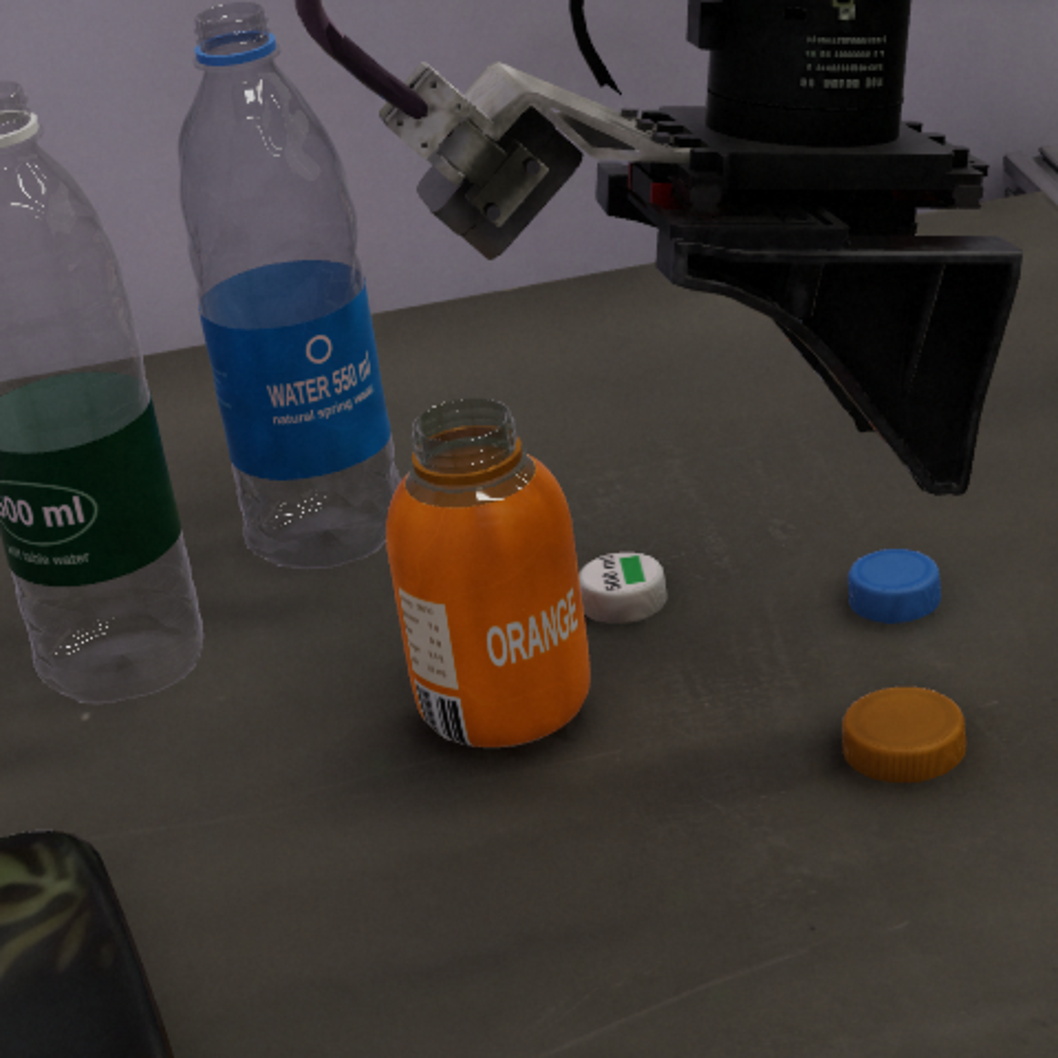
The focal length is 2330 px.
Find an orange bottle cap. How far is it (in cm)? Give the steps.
Position in the image: (891, 750)
Edge pixels: (841, 735), (964, 735)
Apparent span = 964 − 841 = 123 px
Actual span ≈ 3.9 cm
Distance from the camera = focal length × actual span / apparent span = 2330 × 3.9 / 123 = 73.9 cm
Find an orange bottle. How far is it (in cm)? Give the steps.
Position in the image: (499, 505)
Edge pixels: (456, 399), (514, 744)
Apparent span = √((514 − 456)² + (744 − 399)²) = 350 px
Actual span ≈ 11.7 cm
Distance from the camera = focal length × actual span / apparent span = 2330 × 11.7 / 350 = 77.9 cm
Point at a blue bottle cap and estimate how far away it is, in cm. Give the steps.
Position in the image: (902, 571)
Edge pixels: (849, 586), (941, 586)
Apparent span = 941 − 849 = 92 px
Actual span ≈ 3.3 cm
Distance from the camera = focal length × actual span / apparent span = 2330 × 3.3 / 92 = 83.6 cm
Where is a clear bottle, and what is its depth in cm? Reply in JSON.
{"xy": [65, 470], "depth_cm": 79.6}
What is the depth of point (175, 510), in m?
0.839
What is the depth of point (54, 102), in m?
1.120
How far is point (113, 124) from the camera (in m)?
1.130
